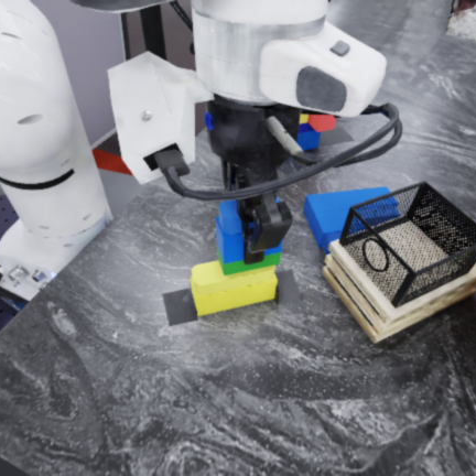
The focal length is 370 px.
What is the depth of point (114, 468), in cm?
33.1
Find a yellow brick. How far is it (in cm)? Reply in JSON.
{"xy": [261, 284], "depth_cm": 42.5}
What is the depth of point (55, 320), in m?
0.424
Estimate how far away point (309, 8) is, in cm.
21.6
